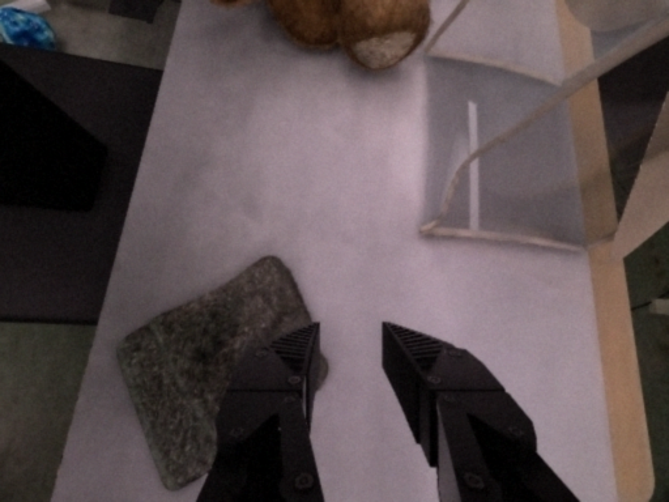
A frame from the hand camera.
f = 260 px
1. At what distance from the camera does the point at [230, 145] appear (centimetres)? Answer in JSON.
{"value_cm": 26.6}
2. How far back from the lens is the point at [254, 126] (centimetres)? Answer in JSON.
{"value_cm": 27.4}
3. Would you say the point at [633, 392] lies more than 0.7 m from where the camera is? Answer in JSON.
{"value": false}
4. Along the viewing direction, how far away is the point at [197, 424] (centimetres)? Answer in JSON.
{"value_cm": 21.0}
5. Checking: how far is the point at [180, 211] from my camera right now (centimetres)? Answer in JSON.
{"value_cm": 24.5}
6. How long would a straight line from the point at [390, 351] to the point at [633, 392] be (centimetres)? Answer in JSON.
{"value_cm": 39.0}
